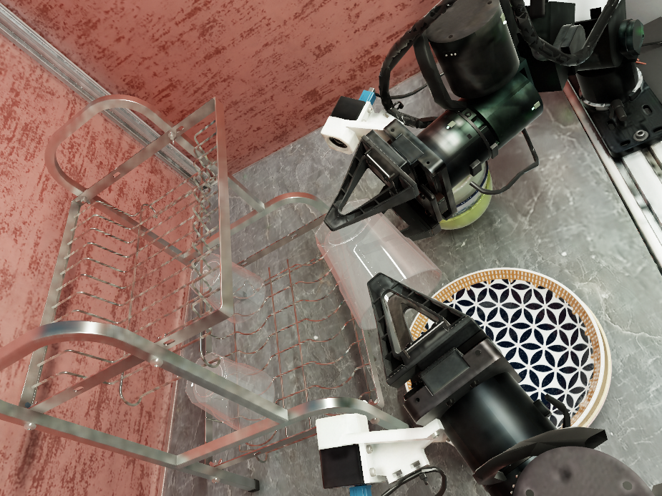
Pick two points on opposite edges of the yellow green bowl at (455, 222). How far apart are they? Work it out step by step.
True span ≈ 6.6 cm
Edge pixels: (444, 229), (490, 200)
Span in pixels = √((490 - 444)² + (229 - 200)²) = 54 px
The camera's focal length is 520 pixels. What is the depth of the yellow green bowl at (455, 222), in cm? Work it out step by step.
Depth = focal length × true span / span in pixels = 520 × 6.6 / 54 = 63.6 cm
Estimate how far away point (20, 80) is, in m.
0.90
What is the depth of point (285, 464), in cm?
68.1
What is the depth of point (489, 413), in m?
0.31
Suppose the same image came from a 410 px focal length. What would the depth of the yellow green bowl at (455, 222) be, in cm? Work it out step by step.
Depth = focal length × true span / span in pixels = 410 × 6.6 / 54 = 50.1 cm
